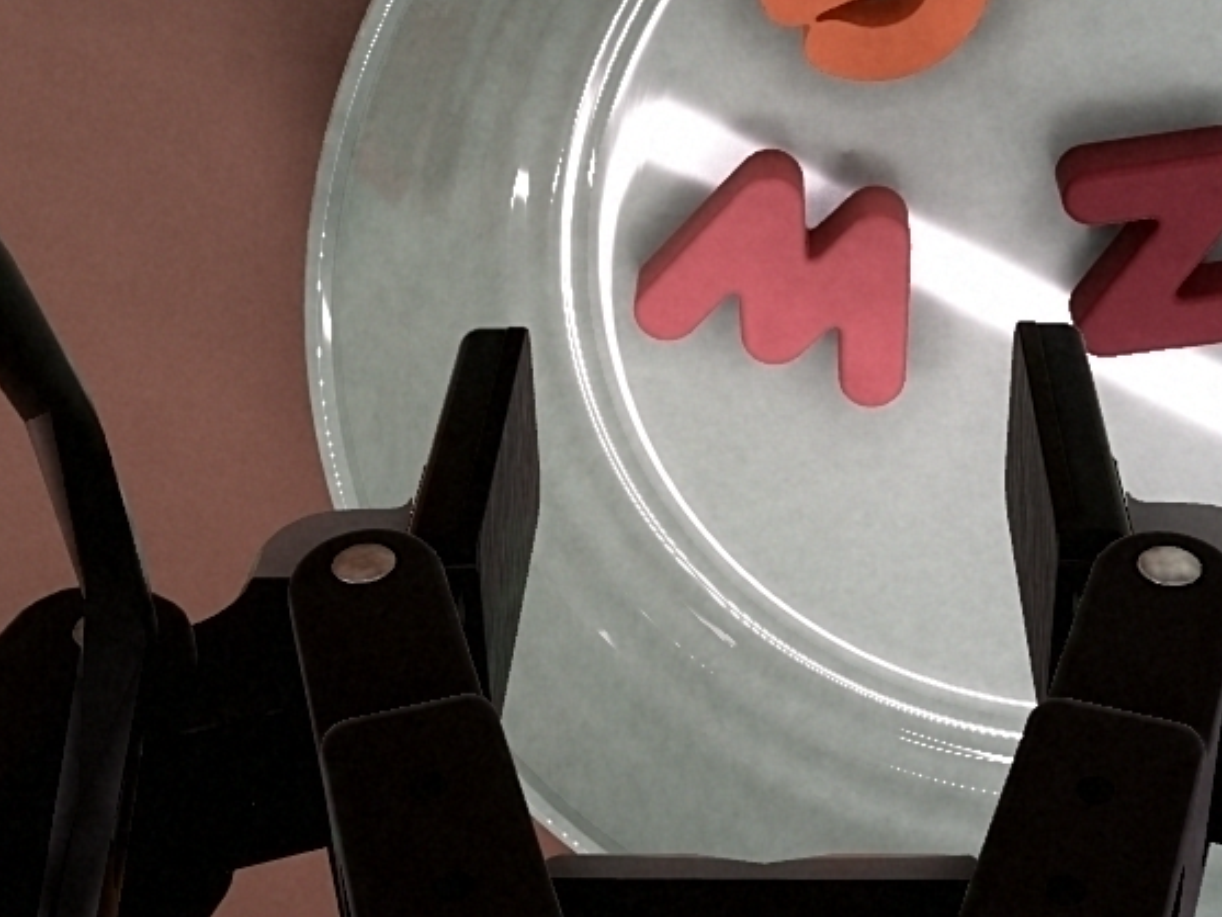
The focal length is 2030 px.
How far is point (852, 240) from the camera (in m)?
0.233
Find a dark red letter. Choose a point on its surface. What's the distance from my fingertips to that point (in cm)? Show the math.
Where the fingertips would meet: pixel (772, 388), depth ≈ 20.4 cm
Dark red letter: pixel (1194, 303), depth ≈ 23.7 cm
Ahead = object depth - fingertip depth = 23.7 - 20.4 = 3.3 cm
Right of the fingertips ≈ 4.9 cm
Down from the fingertips ≈ -0.8 cm
Straight-line distance = sqrt(ahead^2 + right^2 + down^2) = sqrt(3.3^2 + 4.9^2 + (-0.8)^2) = 6.0 cm
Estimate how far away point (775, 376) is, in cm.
25.2
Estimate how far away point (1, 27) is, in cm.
24.5
